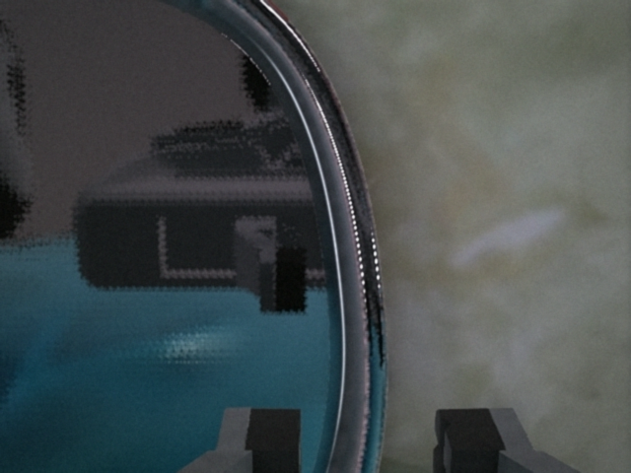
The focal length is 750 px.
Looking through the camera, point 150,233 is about 181 mm away.
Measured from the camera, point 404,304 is 189 mm away.
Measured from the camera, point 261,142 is 175 mm away.
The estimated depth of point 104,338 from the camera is 189 mm.
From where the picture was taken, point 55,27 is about 168 mm away.
